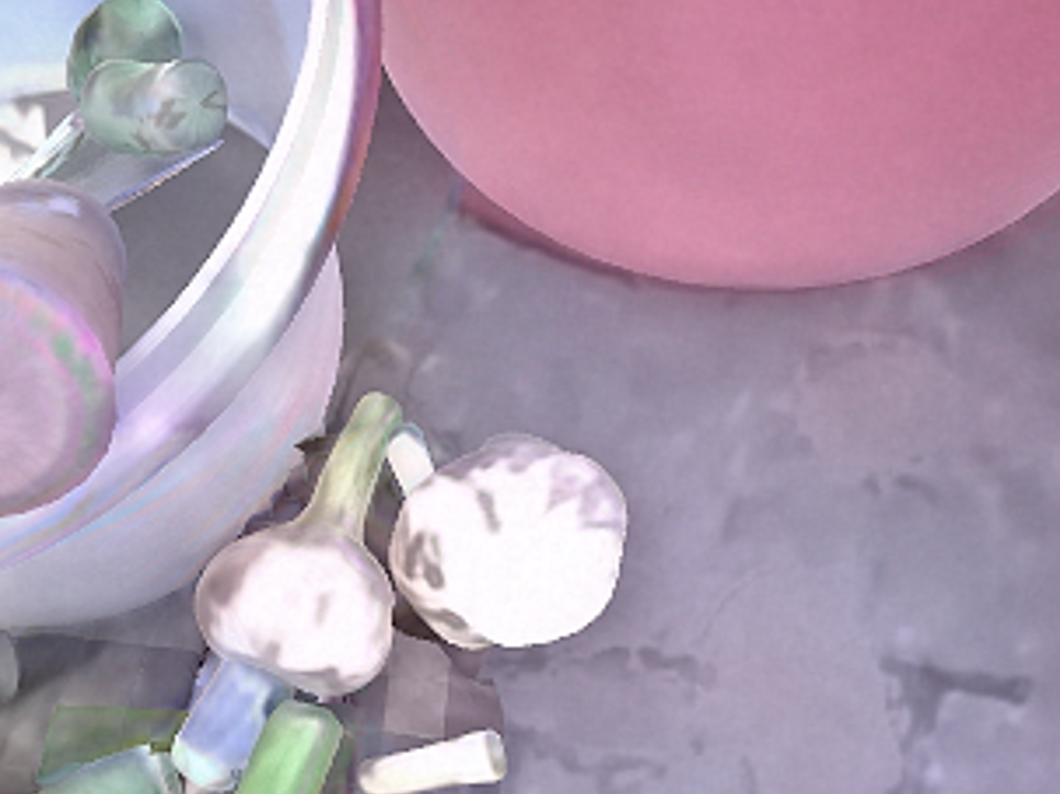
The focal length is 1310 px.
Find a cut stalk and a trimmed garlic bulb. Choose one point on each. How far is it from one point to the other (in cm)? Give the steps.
Cut stalk: pixel (159, 110), depth ≈ 25.6 cm
Trimmed garlic bulb: pixel (495, 536), depth ≈ 26.9 cm
Gap across the image ≈ 10.8 cm
Depth gap = 26.9 - 25.6 = 1.3 cm
Total distance = sqrt(gap across the image^2 + depth gap^2) = sqrt(10.8^2 + 1.3^2) = 10.9 cm
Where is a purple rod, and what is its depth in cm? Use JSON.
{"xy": [15, 299], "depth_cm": 12.3}
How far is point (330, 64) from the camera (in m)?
0.205
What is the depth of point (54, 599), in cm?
26.9
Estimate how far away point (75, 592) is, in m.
0.268
